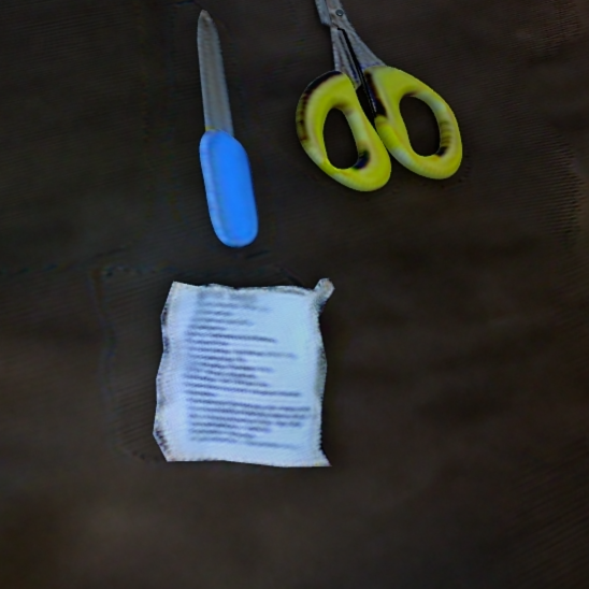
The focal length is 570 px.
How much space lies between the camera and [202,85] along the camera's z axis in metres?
0.18

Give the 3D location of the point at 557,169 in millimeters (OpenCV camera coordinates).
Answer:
(88, -42, 191)

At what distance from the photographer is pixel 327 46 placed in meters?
0.20

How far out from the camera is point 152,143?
6.75 inches

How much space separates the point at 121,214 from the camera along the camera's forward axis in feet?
0.53

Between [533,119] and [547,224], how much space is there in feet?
0.14

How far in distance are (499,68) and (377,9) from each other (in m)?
0.05

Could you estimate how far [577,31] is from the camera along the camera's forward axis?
0.713 feet

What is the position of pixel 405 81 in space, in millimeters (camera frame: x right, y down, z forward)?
(37, -71, 187)

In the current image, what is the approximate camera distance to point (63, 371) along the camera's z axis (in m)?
0.14

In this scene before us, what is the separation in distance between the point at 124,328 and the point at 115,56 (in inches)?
3.64

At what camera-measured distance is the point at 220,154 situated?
0.17 meters

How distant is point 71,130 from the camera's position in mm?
169

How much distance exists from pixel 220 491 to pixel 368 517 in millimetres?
37

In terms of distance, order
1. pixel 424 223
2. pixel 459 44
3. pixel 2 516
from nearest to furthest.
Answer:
1. pixel 2 516
2. pixel 424 223
3. pixel 459 44

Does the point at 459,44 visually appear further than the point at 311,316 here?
Yes

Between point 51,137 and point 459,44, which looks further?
point 459,44
